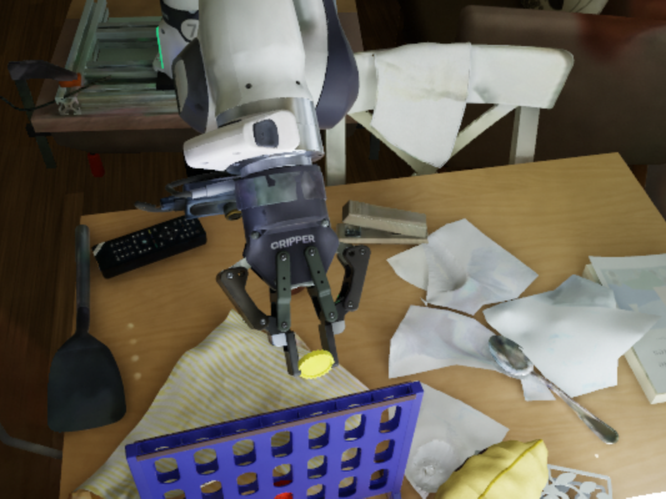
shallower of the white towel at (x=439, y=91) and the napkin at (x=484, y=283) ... napkin
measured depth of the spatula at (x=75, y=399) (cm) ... 90.4
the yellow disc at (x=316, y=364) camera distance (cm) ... 62.2
